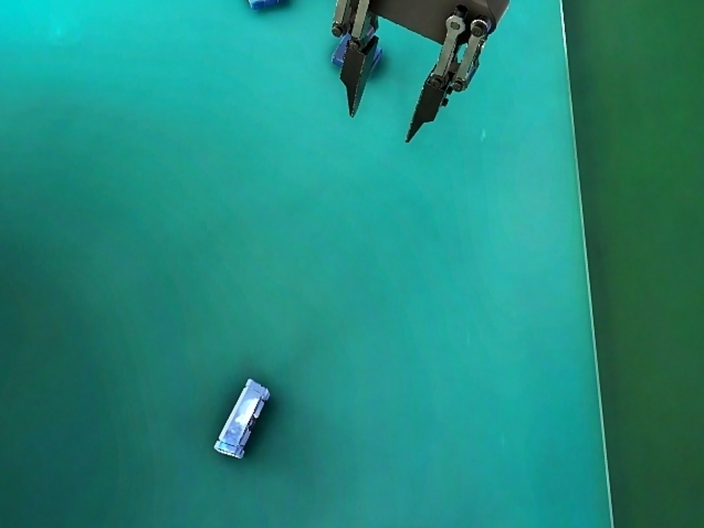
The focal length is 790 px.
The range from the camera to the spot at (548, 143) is 22.1 in.
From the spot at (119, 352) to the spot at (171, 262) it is 2.7 in.
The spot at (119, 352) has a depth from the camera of 20.0 in.
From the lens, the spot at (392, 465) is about 19.4 in away.
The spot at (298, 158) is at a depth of 21.7 in.
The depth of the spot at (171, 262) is 20.7 in.
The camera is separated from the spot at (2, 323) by 20.1 in.
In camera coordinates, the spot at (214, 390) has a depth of 19.8 in.
